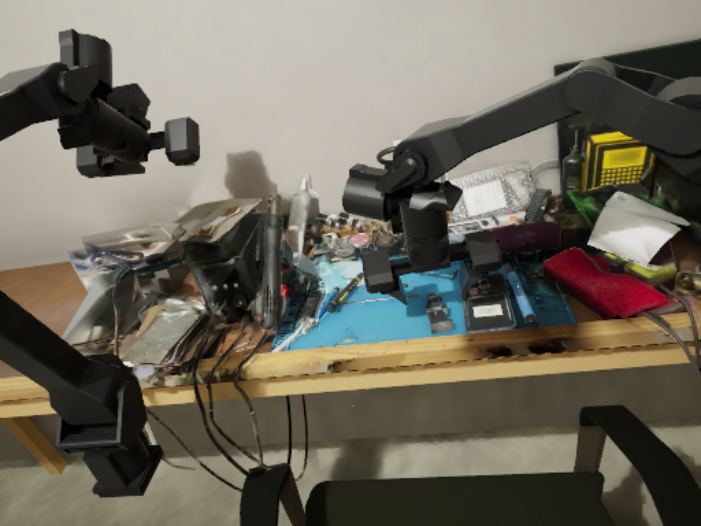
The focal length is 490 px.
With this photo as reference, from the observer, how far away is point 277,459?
1509 mm

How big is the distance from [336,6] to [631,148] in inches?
22.50

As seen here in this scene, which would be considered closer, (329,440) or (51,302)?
(51,302)

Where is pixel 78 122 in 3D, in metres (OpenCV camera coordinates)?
(-0.325, -0.168, 0.582)

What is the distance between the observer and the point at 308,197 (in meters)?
1.017

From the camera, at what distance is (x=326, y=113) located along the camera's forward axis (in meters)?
0.944

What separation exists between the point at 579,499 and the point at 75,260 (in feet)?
3.427

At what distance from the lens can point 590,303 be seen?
28.06 inches

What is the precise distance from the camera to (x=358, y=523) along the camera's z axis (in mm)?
848

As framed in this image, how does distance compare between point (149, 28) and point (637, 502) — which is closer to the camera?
point (149, 28)

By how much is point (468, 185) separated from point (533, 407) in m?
0.737

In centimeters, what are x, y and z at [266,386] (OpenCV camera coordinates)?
(-13.3, 19.6, 77.0)

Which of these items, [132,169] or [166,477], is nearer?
[132,169]

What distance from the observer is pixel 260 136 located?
3.215 feet

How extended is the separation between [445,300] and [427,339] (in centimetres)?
12.3

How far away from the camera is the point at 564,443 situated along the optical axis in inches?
53.76

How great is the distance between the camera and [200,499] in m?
1.448
